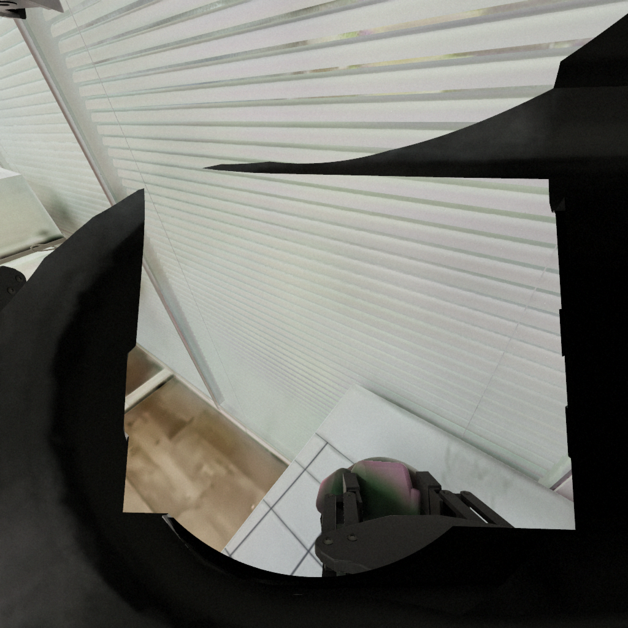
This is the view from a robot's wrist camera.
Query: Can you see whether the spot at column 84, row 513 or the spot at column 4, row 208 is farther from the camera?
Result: The spot at column 4, row 208
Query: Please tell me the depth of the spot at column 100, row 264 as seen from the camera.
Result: 1.6 cm
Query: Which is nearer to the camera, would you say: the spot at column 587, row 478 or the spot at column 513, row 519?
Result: The spot at column 587, row 478
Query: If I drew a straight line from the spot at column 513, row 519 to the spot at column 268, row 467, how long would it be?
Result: 99.0 cm
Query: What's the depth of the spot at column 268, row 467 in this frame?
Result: 116.9 cm
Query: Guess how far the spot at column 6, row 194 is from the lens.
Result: 105.1 cm
